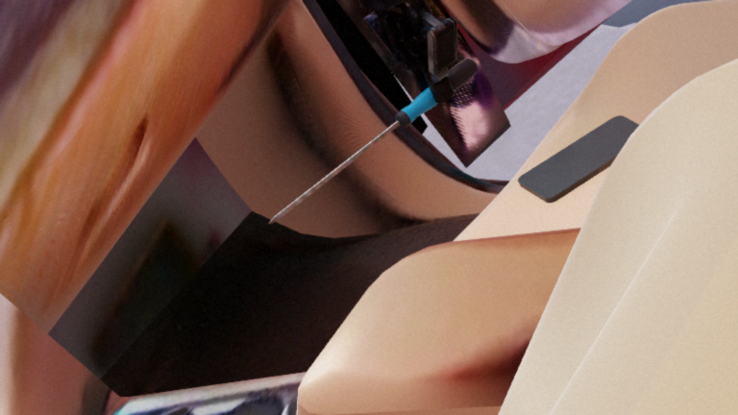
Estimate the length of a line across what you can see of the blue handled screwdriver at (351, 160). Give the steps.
True size ~ 21.8 cm
Edge pixels: (275, 221), (432, 96)
Size in the image = sqrt((432 - 275)**2 + (221 - 96)**2) = 201 px
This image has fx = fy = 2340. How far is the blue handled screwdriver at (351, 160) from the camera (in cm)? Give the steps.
Distance = focal length * true size / size in the image = 2340 * 21.8 / 201 = 253.8 cm
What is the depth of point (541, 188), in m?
2.180
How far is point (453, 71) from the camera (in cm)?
245.2
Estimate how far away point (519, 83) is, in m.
3.024
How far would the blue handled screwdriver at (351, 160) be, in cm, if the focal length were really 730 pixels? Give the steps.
Distance = focal length * true size / size in the image = 730 * 21.8 / 201 = 79.2 cm
